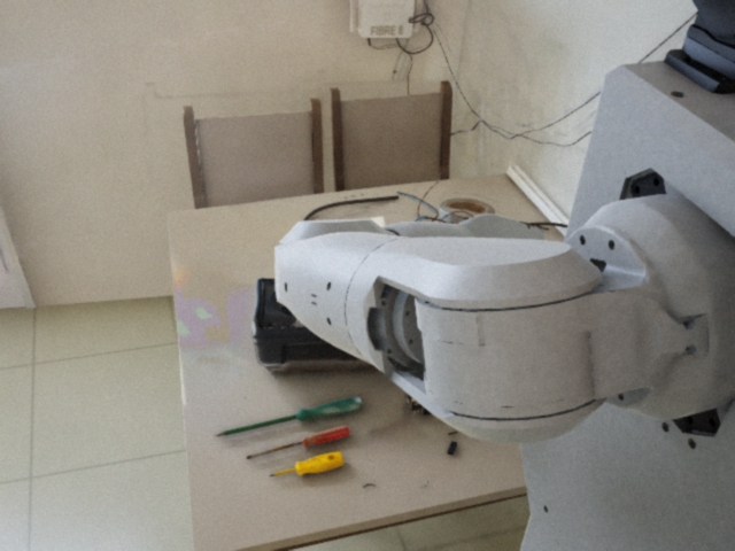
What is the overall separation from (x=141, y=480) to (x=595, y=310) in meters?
1.827

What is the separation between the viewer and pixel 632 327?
1.406 ft

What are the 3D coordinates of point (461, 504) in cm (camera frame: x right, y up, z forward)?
(14.1, -34.5, 107.1)

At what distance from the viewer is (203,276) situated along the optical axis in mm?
1459

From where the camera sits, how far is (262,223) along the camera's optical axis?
5.286 ft

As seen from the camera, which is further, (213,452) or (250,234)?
(250,234)

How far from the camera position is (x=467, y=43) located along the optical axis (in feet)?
6.995

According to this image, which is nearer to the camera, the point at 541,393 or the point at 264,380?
the point at 541,393

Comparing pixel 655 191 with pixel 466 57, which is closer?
pixel 655 191

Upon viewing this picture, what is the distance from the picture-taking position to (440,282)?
17.28 inches

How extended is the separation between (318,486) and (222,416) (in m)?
0.212

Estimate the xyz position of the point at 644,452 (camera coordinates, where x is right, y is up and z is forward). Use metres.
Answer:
(0.219, -0.140, 0.562)

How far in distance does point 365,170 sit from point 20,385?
1289mm

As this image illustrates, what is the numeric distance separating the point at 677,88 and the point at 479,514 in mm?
1638

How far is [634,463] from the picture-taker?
57.8 centimetres

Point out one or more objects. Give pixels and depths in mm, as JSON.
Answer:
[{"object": "yellow screwdriver", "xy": [300, 467], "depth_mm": 1079}, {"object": "green screwdriver", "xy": [350, 406], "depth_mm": 1180}, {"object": "white cable trunking strip", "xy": [544, 209], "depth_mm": 1661}, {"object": "red screwdriver", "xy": [325, 434], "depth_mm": 1130}]

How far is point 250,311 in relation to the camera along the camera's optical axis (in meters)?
1.378

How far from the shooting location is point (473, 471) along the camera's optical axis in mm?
1105
